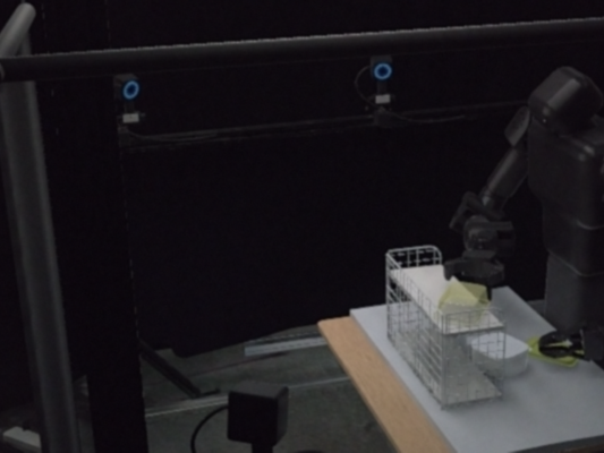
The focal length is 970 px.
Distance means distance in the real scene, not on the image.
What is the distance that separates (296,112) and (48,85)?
816 millimetres

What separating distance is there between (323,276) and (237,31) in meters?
0.949

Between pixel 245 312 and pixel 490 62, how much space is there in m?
1.245

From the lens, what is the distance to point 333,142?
11.062ft

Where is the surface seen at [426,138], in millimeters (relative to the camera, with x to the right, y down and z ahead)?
(441, -311, 3421)

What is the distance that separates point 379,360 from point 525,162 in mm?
717

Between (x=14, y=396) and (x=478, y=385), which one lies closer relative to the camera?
(x=478, y=385)

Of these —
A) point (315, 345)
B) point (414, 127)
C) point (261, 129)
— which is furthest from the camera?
point (315, 345)

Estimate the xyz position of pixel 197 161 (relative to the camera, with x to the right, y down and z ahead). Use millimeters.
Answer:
(-349, -218, 3253)

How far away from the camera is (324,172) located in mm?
3407

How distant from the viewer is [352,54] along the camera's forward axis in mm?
994

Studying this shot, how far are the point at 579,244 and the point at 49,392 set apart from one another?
5.413ft

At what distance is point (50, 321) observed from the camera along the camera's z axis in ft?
4.194

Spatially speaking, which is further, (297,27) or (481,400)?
(297,27)

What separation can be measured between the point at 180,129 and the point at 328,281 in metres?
0.797

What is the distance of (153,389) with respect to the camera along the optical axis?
365.9 cm

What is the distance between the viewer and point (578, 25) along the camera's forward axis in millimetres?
1047

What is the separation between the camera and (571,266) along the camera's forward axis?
8.436ft

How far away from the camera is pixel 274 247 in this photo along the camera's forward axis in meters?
3.417

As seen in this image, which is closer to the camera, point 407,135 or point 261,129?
point 261,129

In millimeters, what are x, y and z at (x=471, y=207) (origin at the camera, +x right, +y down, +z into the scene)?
(495, -55, 2815)

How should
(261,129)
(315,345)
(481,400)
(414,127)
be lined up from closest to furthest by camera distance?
(481,400), (261,129), (414,127), (315,345)

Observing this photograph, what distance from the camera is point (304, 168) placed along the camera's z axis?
133.13 inches
